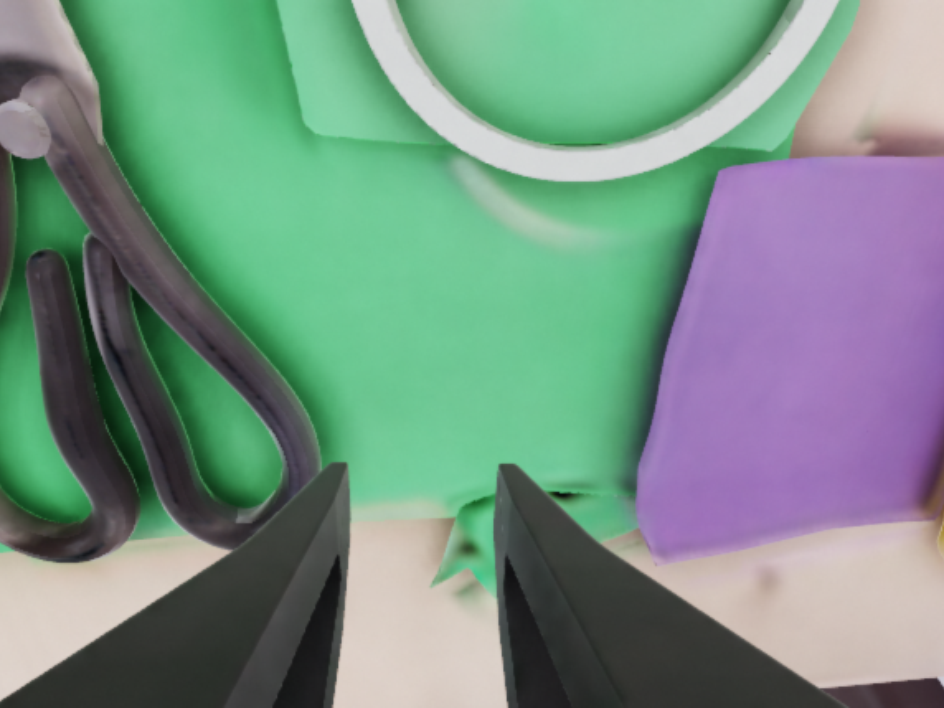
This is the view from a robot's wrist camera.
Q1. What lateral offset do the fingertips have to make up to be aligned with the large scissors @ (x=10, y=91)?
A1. left 7.3 centimetres

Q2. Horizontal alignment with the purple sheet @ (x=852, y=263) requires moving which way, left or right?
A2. right

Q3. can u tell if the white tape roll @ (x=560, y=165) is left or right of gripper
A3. right

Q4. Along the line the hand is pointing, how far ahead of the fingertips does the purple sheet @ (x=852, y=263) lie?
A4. roughly 5.2 centimetres

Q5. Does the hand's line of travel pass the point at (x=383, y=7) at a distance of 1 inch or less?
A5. nope

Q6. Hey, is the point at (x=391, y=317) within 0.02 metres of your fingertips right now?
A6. nope

